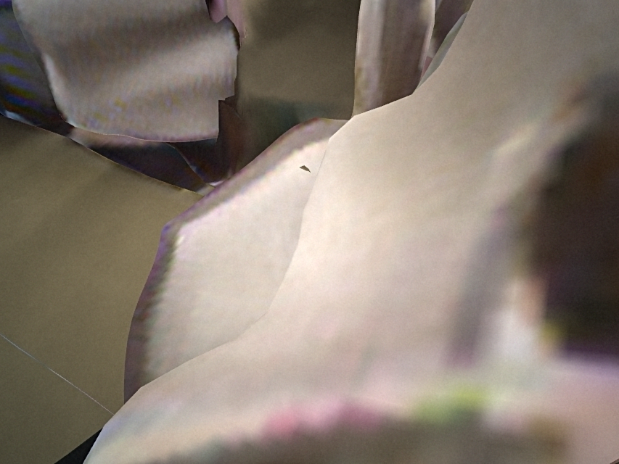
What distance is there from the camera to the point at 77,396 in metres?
0.197

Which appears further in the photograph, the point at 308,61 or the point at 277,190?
the point at 308,61

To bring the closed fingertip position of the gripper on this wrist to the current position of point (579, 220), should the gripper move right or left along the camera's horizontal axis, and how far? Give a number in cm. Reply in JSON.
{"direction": "right", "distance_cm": 1.9}

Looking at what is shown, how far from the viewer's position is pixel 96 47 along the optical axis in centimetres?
23.6

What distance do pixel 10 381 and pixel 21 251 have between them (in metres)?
0.069

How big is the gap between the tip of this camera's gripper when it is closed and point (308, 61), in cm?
16.5

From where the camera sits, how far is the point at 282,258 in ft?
0.377

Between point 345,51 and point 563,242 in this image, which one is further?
point 345,51

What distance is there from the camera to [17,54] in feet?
0.968

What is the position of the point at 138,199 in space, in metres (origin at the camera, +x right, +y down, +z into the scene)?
(-0.091, -0.018, 0.266)

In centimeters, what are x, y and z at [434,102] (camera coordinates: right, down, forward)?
(1.6, -1.6, 6.2)

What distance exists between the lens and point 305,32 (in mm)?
246

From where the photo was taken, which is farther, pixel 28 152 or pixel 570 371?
pixel 28 152

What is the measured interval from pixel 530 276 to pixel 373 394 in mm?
14

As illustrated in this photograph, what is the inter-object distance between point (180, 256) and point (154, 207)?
0.487 feet

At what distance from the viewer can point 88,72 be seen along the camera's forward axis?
0.245 meters

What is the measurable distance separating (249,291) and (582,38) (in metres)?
0.083

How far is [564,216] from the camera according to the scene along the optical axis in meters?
0.036

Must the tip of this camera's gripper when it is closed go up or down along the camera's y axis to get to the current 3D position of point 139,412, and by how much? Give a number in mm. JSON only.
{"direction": "up", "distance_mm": 23}

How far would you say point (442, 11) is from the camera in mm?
150

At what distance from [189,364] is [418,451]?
2.9cm

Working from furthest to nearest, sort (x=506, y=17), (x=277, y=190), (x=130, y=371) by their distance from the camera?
(x=277, y=190) > (x=130, y=371) > (x=506, y=17)

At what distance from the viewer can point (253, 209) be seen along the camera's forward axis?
4.89 inches

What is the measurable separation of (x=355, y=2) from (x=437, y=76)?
8.80 inches

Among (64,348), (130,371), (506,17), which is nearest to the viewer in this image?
(506,17)

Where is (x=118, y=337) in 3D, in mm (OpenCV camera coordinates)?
(-81, 45, 213)

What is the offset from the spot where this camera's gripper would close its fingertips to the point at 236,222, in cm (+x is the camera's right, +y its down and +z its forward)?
(-1.9, -4.1, 1.2)
